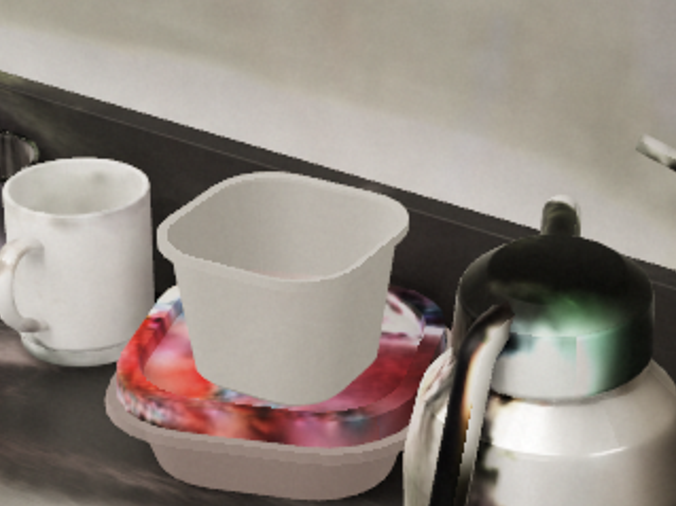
Tell me how far into the scene the steel coffee pot @ column 484, row 458 sits, measured from the camera.
=> 89.9 cm
Tell me how far into the scene the point at column 174, row 166 sits, measured from the camera.
=> 122.3 cm
Tell me how far into the scene the white mug @ column 60, row 223 sits, measured from the camera.
=> 114.7 cm
Tell me how far into the scene the plastic tub @ column 297, row 263 sits, measured from the camera.
=> 111.6 cm
